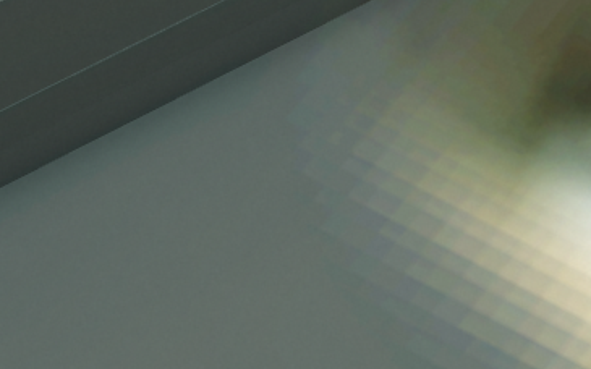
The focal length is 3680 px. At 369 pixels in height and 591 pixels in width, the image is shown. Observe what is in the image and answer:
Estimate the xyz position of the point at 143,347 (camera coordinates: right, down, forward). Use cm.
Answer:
(-2.1, 2.2, 50.9)

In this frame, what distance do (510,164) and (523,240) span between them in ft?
0.045

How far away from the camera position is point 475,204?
0.525 meters

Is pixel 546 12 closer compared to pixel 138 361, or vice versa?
pixel 138 361

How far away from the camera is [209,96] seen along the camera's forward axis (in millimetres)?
537

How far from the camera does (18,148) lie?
52.3 cm

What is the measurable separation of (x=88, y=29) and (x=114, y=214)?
2.7 cm

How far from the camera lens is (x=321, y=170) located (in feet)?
1.734

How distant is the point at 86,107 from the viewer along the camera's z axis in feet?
1.726

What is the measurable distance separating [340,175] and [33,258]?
46 millimetres

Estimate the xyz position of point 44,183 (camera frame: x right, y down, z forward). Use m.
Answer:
(-0.036, 0.000, 0.526)

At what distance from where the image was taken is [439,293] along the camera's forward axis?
515mm

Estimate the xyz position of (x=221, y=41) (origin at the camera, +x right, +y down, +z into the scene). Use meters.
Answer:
(-0.011, -0.021, 0.534)

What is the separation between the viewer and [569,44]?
544 millimetres

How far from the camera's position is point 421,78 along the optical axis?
53.9 cm

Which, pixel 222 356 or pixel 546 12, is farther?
pixel 546 12

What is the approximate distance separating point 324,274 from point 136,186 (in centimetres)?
3.1

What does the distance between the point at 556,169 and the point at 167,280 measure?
59mm

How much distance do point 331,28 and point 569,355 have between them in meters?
0.067

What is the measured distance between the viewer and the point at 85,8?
0.513m
